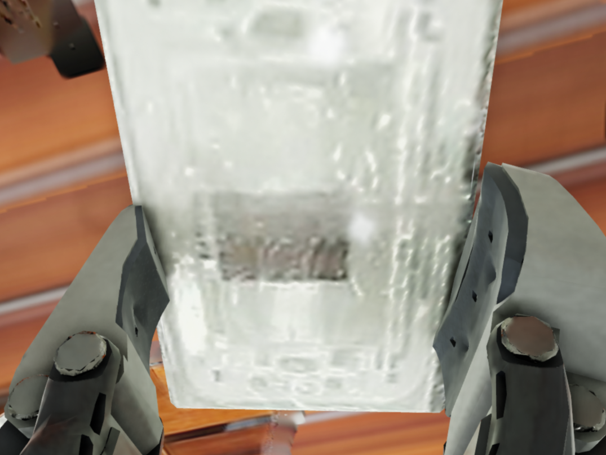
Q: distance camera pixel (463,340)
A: 0.113 metres
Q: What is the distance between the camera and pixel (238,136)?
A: 0.106 metres
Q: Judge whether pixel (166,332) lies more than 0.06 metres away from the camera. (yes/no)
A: yes
